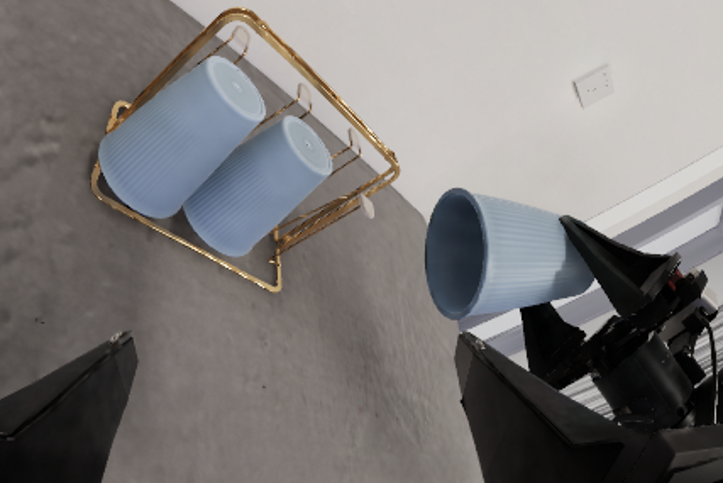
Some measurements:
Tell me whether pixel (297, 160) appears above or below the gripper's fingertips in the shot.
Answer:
above
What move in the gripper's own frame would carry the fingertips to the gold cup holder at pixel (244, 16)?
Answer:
1.7 inches to the left / 4.5 inches up / 9.4 inches forward
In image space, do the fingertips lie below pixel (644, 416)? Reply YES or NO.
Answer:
NO
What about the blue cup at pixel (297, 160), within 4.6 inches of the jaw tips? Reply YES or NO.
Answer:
NO
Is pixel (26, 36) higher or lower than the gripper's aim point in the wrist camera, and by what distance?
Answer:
5.1 inches up
